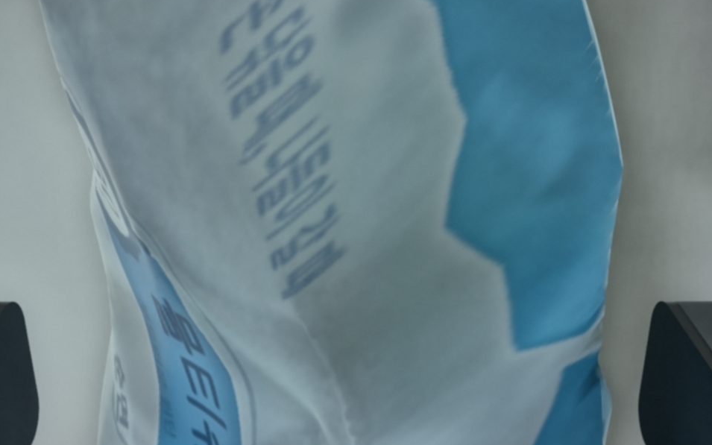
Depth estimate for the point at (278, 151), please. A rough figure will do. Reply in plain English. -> 0.09 meters or so.
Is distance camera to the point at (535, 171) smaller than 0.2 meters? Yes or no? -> Yes.
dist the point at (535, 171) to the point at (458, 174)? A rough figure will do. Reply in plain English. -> Just about 0.01 meters.
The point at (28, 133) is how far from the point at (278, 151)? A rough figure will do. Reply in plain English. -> Just about 0.08 meters.
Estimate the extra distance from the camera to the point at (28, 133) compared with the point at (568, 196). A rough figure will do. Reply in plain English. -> 0.05 meters farther.
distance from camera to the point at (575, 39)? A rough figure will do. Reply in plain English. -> Estimated at 0.09 meters.
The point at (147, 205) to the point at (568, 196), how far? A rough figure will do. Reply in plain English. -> ~0.05 meters
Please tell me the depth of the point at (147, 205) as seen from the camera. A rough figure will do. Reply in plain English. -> 0.09 meters from the camera.
